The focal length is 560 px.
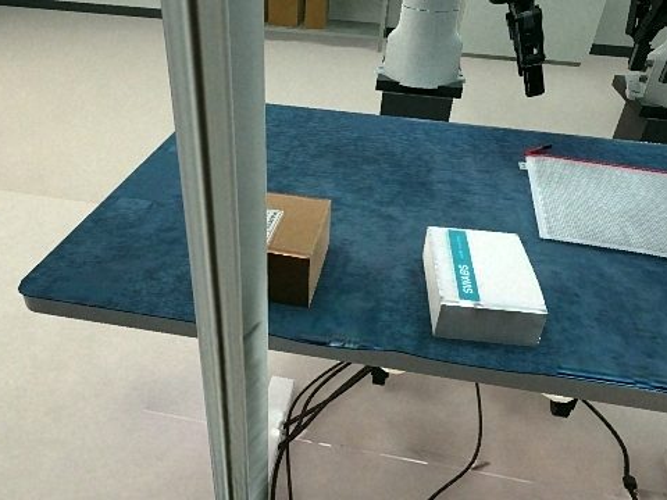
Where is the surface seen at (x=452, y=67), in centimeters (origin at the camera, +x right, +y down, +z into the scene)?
(23.5, -36.4, 112.7)

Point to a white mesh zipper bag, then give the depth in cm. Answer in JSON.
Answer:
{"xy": [581, 209], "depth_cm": 75.8}

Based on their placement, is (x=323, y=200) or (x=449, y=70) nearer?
(x=323, y=200)

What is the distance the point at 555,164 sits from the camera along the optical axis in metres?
0.868

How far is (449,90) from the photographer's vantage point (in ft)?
3.685

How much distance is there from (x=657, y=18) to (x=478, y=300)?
55.8cm

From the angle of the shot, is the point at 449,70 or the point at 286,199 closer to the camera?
the point at 286,199

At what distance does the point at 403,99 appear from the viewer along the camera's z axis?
1.136m

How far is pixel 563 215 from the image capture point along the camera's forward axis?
738mm

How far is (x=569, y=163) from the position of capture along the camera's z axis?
34.42 inches

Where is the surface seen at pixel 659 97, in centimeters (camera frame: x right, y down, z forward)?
(61.3, -28.7, 109.4)

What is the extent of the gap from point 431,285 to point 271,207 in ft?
0.610

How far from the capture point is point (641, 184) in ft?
2.734

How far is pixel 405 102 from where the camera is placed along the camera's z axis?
1138 mm

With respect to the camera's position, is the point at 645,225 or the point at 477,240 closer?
the point at 477,240

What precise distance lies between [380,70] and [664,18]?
20.72 inches

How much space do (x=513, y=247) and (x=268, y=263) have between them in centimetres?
26.0

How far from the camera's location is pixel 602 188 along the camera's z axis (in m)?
0.815
